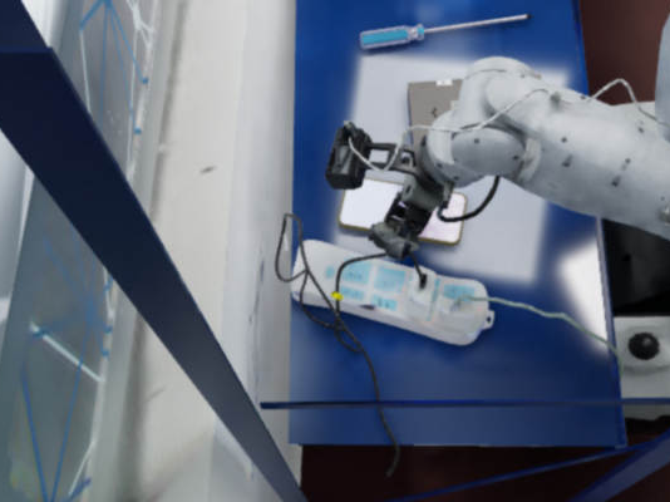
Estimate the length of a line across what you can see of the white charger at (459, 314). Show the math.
Real size: about 4.2 cm
Endpoints: (436, 309), (472, 318)
Apparent size = sqrt((472 - 436)^2 + (318 - 309)^2) = 37 px
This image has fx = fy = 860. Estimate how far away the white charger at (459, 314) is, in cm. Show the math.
Depth = focal length * real size / apparent size = 860 * 4.2 / 37 = 97.6 cm
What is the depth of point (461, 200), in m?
1.102
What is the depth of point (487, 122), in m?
0.796
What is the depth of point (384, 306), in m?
1.034
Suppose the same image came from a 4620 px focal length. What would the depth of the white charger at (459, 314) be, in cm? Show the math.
Depth = focal length * real size / apparent size = 4620 * 4.2 / 37 = 524.4 cm
